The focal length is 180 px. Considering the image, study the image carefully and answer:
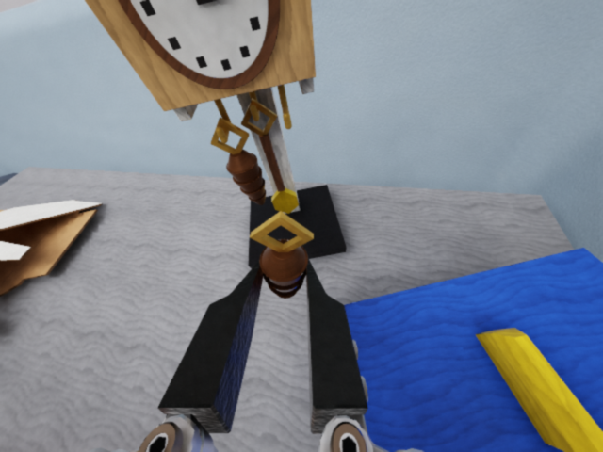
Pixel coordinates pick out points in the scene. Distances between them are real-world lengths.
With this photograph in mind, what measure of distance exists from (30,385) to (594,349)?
0.43 meters

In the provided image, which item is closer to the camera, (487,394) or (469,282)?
(487,394)

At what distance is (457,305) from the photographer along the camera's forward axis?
113mm

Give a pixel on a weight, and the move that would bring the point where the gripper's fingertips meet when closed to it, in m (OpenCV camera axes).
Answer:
[284, 258], offset (0.001, -0.005, -0.020)

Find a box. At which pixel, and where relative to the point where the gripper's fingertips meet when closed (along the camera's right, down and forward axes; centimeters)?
(40, 227), offset (-43.5, -1.6, 21.2)

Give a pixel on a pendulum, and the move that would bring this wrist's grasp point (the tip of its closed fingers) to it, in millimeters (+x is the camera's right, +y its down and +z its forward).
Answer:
(285,198), offset (-7, -47, 87)

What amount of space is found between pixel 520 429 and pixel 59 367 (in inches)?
14.26

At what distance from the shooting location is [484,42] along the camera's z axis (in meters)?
0.20

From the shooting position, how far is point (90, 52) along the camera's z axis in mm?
321

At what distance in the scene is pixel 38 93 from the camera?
1.378 feet

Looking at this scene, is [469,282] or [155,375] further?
[155,375]

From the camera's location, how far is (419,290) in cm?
12.0

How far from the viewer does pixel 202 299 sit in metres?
0.20

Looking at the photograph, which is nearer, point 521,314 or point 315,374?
point 315,374

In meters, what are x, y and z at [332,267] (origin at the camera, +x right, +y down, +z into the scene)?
(0.034, 0.046, 0.201)

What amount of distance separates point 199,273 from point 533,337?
0.28m

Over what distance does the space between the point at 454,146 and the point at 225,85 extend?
0.35m

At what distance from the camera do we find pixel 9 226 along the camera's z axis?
25.8 centimetres

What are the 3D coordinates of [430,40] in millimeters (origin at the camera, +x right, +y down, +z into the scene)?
(148, -214, 209)

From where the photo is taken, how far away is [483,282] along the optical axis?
117mm
